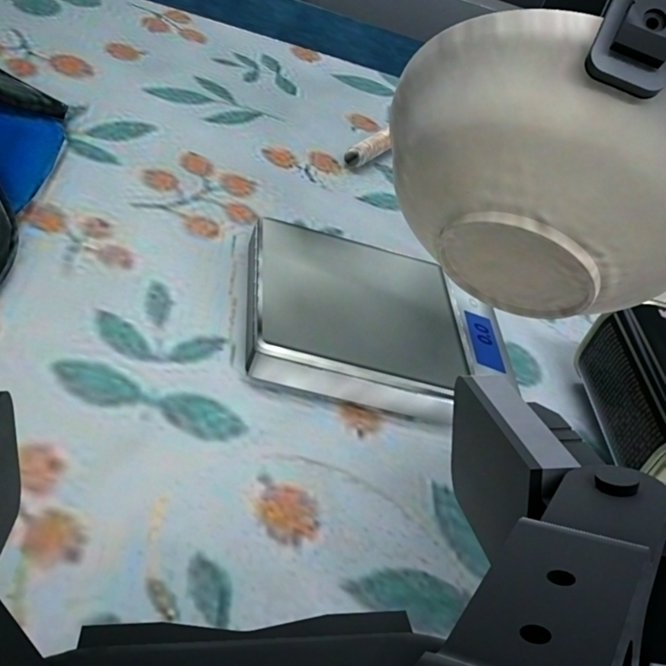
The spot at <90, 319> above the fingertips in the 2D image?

yes

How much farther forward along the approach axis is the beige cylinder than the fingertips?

~41 cm

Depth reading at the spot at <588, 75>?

~25 cm

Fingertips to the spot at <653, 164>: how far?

~16 cm

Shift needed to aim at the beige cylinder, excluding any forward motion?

8 cm to the right, 0 cm up

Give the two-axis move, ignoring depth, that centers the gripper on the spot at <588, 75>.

10 cm to the right, 6 cm up

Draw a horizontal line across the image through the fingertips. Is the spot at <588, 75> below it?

no

